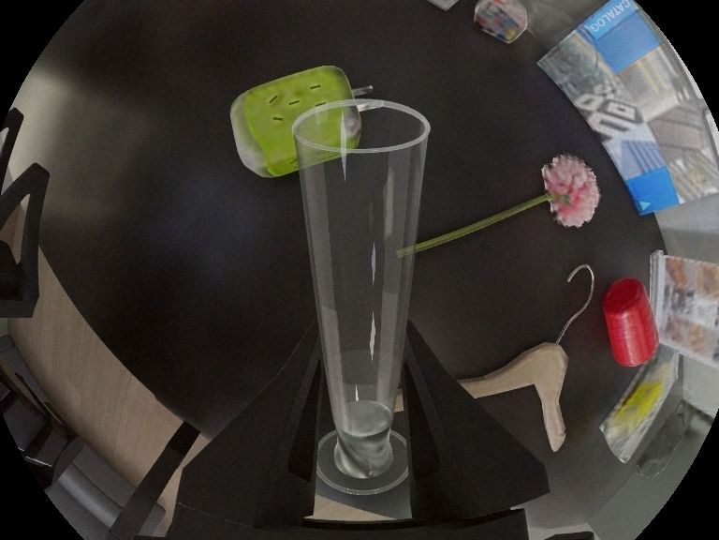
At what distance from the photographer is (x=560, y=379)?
223 millimetres

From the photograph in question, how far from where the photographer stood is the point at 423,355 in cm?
7.9

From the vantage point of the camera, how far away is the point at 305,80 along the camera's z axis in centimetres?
12.4

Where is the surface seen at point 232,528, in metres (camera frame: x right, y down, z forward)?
(-0.023, 0.046, 0.027)

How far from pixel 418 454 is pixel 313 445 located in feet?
0.127

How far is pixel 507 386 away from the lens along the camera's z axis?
8.53 inches

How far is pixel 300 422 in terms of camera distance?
0.279 ft

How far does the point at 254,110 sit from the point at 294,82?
0.094 ft

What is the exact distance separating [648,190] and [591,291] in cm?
17.1

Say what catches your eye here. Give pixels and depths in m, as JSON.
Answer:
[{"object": "grey yellow packet", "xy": [613, 424], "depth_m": 0.247}, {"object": "pink artificial flower", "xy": [567, 187], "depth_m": 0.170}, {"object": "wooden clothes hanger", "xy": [535, 362], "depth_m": 0.216}, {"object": "small colourful box", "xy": [511, 22], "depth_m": 0.143}, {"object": "blue patterned rectangle", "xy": [607, 113], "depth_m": 0.165}, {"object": "red cylinder", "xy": [626, 299], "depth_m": 0.185}]

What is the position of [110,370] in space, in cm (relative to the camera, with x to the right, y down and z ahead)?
(-138.9, 56.2, 94.1)

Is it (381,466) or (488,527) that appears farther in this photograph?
(381,466)

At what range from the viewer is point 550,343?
220 millimetres

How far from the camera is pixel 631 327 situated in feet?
0.577

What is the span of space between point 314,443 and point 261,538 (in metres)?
0.057

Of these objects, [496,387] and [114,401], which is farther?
[114,401]

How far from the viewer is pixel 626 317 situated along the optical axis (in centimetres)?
17.8

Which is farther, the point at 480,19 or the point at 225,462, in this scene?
the point at 480,19
